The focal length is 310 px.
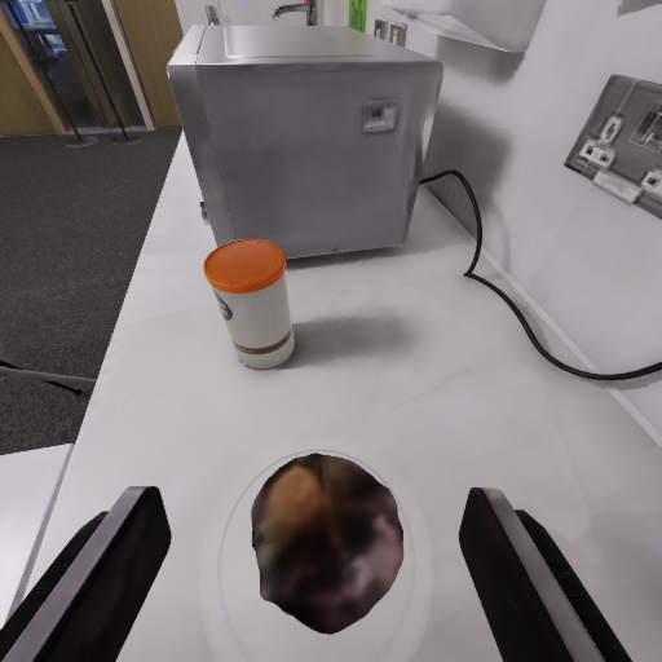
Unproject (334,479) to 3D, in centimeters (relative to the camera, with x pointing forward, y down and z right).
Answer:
(10.5, 5.0, 0.1)

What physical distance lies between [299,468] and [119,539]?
54mm

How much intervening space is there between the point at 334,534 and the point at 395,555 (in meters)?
0.019

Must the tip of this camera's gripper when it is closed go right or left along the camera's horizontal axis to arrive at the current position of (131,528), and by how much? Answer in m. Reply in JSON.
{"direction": "left", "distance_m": 0.038}

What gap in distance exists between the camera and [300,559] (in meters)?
0.090

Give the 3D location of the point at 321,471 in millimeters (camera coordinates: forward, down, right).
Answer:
(108, 49, -3)

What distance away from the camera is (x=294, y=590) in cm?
8.5

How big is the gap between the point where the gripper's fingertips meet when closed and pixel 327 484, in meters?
0.017

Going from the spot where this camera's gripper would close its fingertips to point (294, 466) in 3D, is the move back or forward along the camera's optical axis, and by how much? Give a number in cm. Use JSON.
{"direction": "forward", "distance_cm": 1.8}

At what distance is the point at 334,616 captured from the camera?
3.23 inches

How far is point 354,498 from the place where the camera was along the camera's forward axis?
102 mm

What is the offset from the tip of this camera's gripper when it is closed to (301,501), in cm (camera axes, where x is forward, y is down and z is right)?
(1.1, 1.1, -0.5)

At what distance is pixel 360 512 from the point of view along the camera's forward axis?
98mm

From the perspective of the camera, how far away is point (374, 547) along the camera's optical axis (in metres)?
0.092

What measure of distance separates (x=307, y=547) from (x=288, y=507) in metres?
0.012

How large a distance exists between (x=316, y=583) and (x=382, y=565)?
19mm

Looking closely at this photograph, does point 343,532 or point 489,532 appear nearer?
point 489,532

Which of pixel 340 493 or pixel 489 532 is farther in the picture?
pixel 340 493

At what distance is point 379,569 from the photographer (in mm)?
89

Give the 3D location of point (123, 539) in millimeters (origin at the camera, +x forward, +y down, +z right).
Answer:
(64, 43, -43)

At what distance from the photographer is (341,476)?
4.14 inches

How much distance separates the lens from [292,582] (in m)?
0.086

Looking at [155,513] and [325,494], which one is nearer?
[155,513]

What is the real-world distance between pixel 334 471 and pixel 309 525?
18mm
